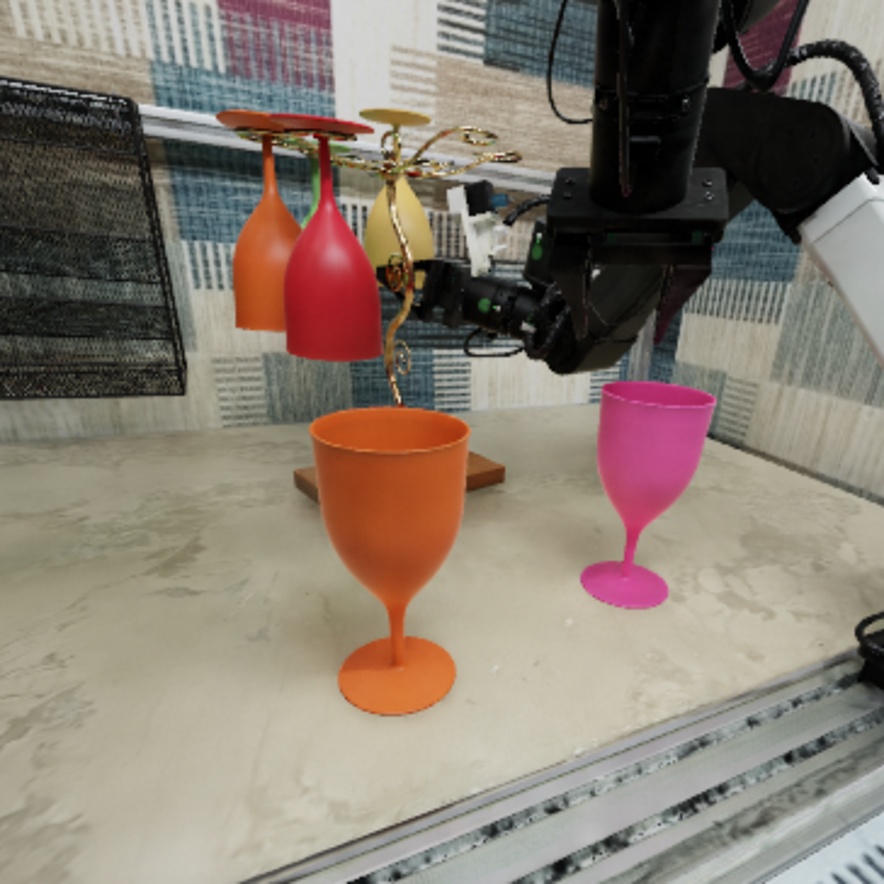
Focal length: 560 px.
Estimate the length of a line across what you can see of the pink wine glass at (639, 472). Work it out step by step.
Physical size ≈ 18.3 cm
Edges: (607, 604), (662, 384)
Size in pixels = √((662 - 607)² + (604 - 384)²) = 227 px
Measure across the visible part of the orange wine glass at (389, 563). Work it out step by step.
Physical size ≈ 18.4 cm
Edges: (389, 408), (389, 715)
Size in pixels = 715 - 408 = 307 px
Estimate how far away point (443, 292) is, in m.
0.609
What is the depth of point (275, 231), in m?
0.489
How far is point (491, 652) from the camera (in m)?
0.395
